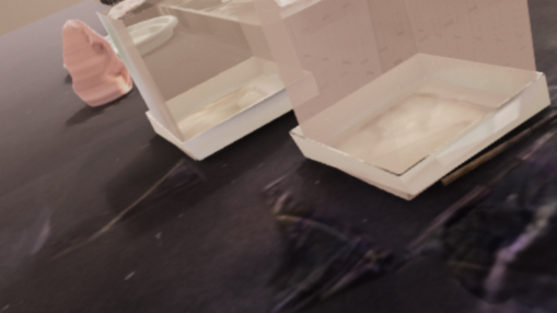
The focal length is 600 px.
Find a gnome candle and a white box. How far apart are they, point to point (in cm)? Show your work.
Gnome candle: pixel (91, 62), depth ≈ 57.3 cm
White box: pixel (524, 102), depth ≈ 29.6 cm
Gap in the image plane ≈ 34.3 cm
Depth gap = 57.3 − 29.6 = 27.7 cm
Total distance = √(gap in the image plane² + depth gap²) = √(34.3² + 27.7²) = 44.1 cm
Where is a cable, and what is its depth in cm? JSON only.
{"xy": [530, 130], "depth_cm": 28.6}
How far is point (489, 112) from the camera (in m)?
0.283
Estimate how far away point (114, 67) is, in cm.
58.7
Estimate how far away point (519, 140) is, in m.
0.285
